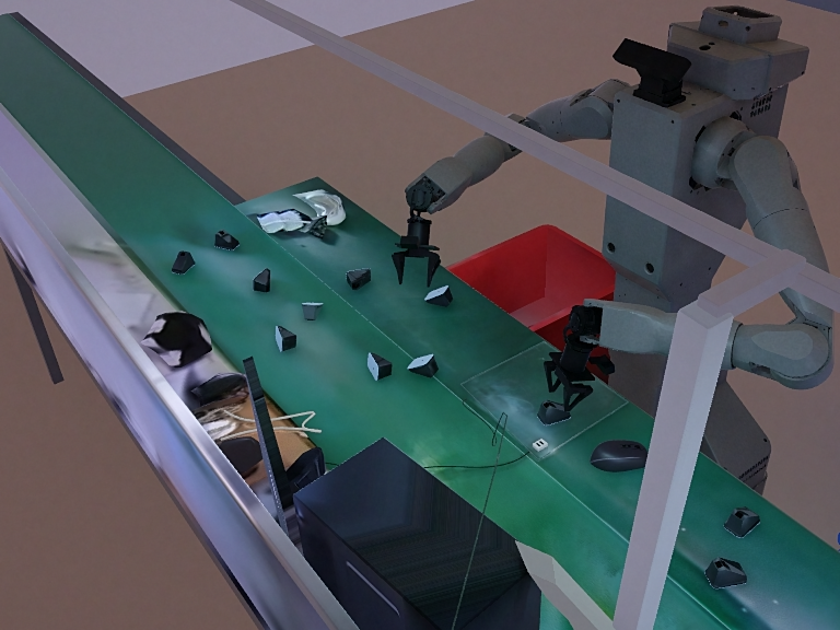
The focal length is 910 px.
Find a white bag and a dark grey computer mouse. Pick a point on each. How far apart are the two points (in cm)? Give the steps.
White bag: at (335, 206), depth ≈ 285.5 cm
Dark grey computer mouse: at (623, 456), depth ≈ 195.3 cm
Difference in the image plane ≈ 95.0 cm
Depth difference = 285.5 - 195.3 = 90.2 cm
Total distance = √(difference in the image plane² + depth difference²) = √(95.0² + 90.2²) = 131.0 cm
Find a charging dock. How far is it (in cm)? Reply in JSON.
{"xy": [552, 410], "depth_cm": 206.9}
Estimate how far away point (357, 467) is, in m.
1.445
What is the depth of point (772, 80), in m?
1.942
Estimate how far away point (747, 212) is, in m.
1.880
